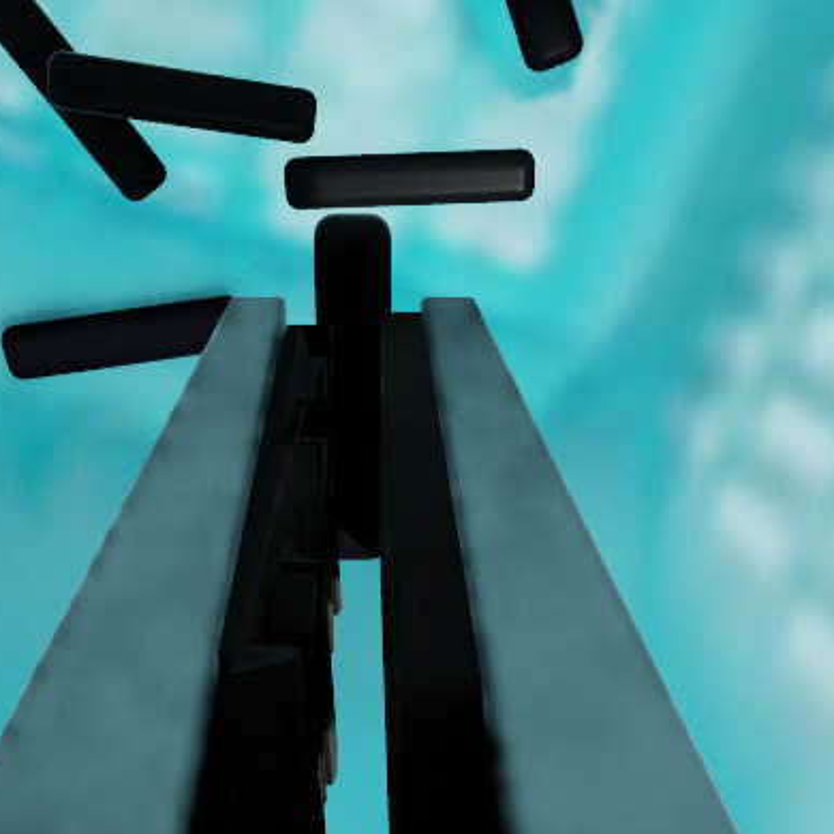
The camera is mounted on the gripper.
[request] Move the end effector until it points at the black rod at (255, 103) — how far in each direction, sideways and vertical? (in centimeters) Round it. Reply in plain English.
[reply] 1 centimeter left and 2 centimeters up in the end effector's frame.
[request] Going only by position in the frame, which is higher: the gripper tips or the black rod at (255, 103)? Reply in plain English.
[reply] The black rod at (255, 103) is higher in the frame.
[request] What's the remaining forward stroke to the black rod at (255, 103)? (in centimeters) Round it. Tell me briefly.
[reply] 4 centimeters along the approach axis.
